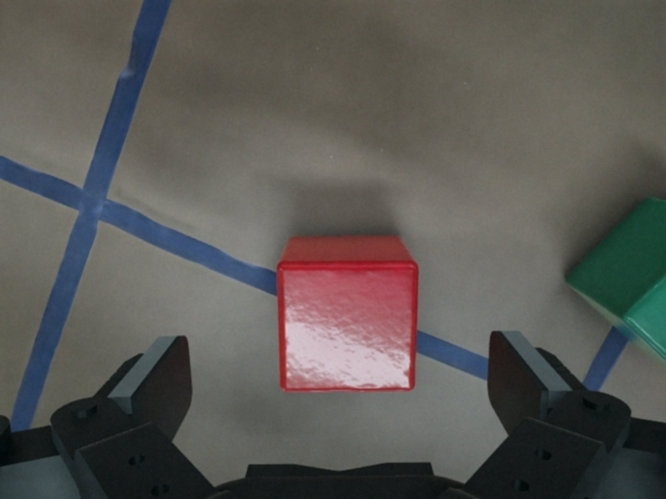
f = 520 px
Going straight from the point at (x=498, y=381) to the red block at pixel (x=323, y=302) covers 6 cm.
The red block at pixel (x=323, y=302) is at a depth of 18 cm.
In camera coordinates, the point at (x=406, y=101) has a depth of 21 cm.
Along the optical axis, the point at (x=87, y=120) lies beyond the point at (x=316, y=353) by 3 cm.
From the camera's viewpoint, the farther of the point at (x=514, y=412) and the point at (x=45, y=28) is the point at (x=45, y=28).
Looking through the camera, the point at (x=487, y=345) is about 24 cm away.
